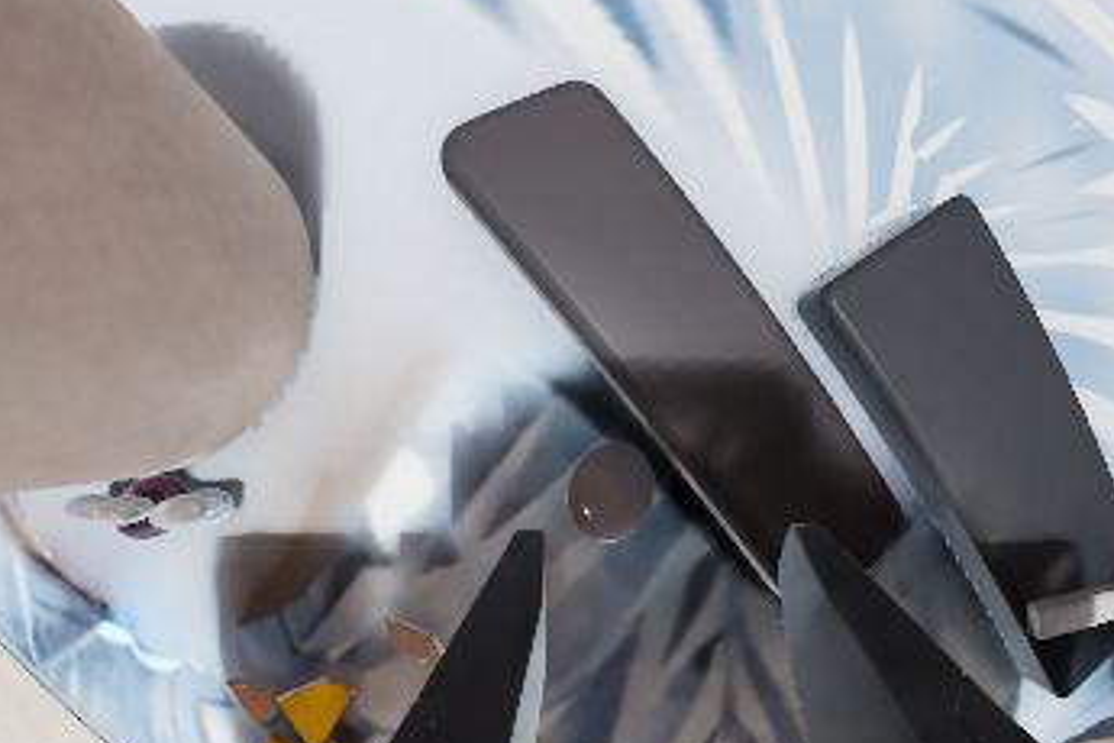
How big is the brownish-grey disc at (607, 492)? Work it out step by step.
Physical size ≈ 2.1 cm
Edge pixels: (575, 526), (645, 455)
Size in pixels = √((645 - 575)² + (526 - 455)²) = 100 px
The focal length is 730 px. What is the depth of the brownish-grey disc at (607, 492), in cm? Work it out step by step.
Depth = focal length × physical size / size in pixels = 730 × 2.1 / 100 = 15.3 cm
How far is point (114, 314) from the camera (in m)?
0.082
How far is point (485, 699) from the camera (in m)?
0.071
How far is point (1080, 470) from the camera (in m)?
0.143
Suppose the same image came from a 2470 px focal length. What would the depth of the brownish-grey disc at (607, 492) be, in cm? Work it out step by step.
Depth = focal length × physical size / size in pixels = 2470 × 2.1 / 100 = 51.9 cm
